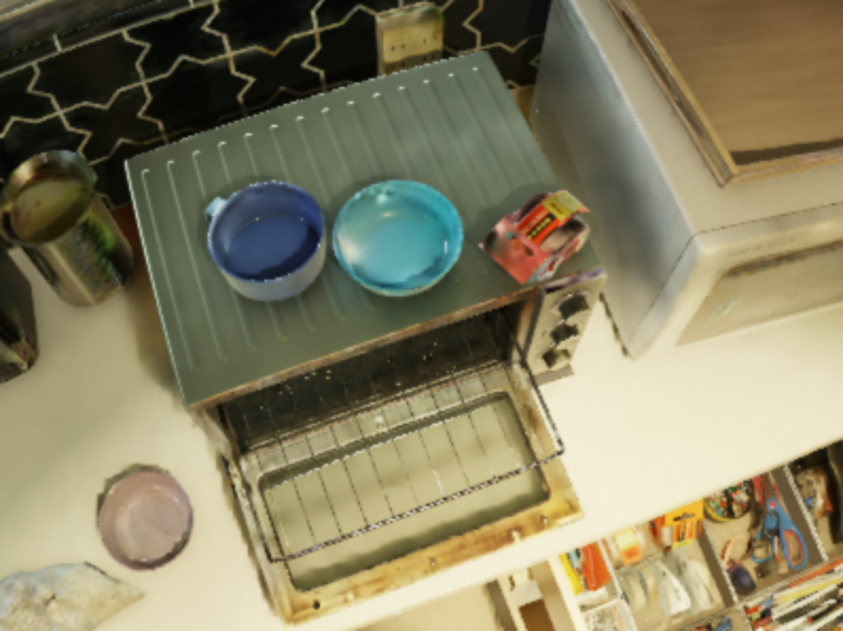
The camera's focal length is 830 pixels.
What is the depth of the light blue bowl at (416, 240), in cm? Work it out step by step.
True size ≈ 11.3 cm
Edges: (354, 279), (441, 192)
Size in pixels = √((441 − 354)² + (279 − 192)²) = 123 px
Distance from the camera = focal length × true size ÷ size in pixels = 830 × 11.3 ÷ 123 = 76.3 cm
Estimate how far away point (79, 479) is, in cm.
92.8
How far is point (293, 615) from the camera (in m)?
0.839
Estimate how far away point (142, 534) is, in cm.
91.1
